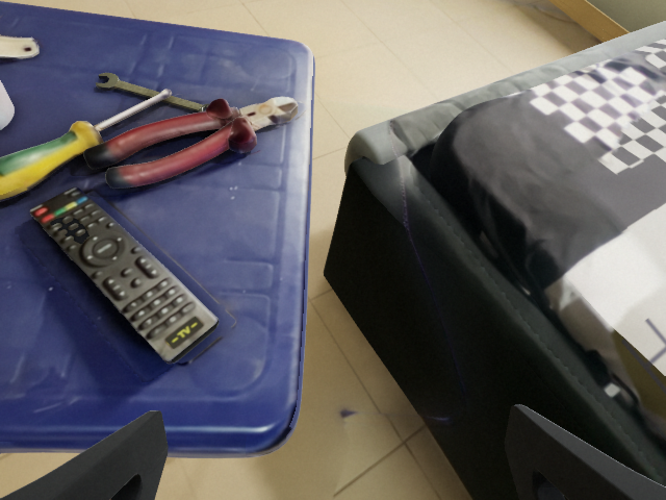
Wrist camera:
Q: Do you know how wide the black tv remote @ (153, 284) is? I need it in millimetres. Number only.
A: 42
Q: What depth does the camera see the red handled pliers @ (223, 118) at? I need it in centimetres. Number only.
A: 38.9
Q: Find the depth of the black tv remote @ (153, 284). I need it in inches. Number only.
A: 11.8
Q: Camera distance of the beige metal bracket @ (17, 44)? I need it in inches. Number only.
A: 16.4
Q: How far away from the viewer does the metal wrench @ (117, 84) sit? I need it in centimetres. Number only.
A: 41.0
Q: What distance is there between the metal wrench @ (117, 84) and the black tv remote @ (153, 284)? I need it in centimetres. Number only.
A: 23.1
